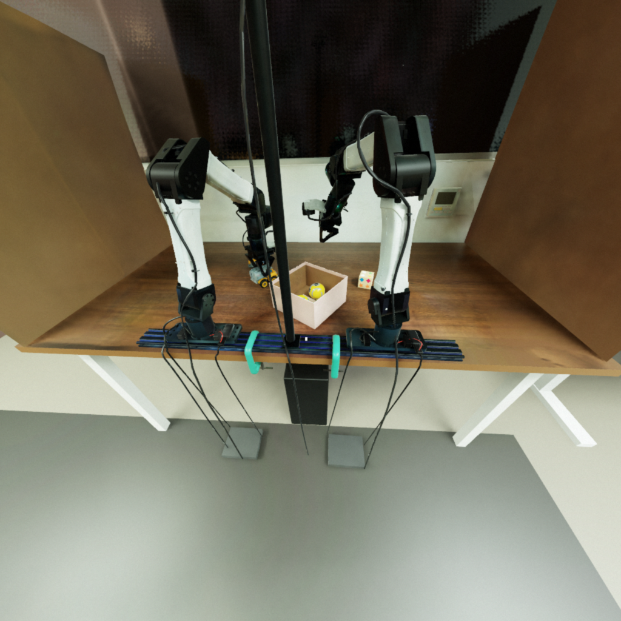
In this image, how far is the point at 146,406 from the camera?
1.037 metres

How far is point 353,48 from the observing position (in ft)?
2.622

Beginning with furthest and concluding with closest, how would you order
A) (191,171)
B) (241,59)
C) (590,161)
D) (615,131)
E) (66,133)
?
(66,133) > (590,161) > (615,131) > (191,171) > (241,59)

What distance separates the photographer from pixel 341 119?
92.2 centimetres

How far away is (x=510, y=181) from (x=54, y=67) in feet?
5.328

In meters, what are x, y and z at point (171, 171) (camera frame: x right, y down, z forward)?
(-0.265, -0.265, 0.419)

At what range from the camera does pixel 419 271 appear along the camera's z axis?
944 millimetres

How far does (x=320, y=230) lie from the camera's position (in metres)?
0.748

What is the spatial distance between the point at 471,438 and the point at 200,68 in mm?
1943

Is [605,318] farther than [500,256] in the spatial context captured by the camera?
No

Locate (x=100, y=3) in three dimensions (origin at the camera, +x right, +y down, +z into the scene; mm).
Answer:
(-740, -1085, 777)

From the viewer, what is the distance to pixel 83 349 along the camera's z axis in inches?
25.41

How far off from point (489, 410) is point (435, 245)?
782 mm

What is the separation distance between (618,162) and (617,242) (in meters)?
0.195

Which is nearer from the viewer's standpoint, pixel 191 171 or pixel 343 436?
pixel 191 171

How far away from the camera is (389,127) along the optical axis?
14.60 inches

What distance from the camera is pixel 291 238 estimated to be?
1224 millimetres
